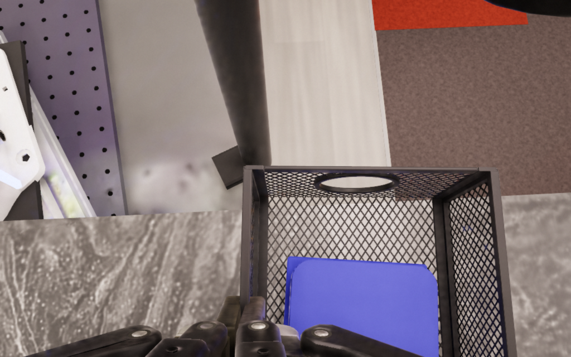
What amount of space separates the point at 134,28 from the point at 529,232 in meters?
0.484

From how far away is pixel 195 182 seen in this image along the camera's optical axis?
20.63 inches

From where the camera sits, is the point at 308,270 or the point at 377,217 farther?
the point at 377,217

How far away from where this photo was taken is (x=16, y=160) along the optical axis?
45.8cm

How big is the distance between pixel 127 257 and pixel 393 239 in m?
0.188

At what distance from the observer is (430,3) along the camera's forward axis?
4.880 feet

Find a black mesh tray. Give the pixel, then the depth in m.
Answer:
(446, 268), 0.230 m

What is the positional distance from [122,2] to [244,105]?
0.335 meters

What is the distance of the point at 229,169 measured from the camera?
1.690 feet

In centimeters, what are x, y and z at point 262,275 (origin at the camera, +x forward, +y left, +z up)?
(22.9, 1.1, -4.8)

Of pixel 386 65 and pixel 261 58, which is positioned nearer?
pixel 261 58

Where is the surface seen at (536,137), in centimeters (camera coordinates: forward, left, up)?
(138.4, -74.7, 12.2)

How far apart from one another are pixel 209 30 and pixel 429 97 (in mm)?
1265

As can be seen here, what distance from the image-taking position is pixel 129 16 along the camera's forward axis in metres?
0.573

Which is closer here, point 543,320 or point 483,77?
point 543,320

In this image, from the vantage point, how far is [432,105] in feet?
4.608

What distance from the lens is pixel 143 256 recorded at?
32.5 cm

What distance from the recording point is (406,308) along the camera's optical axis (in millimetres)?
187
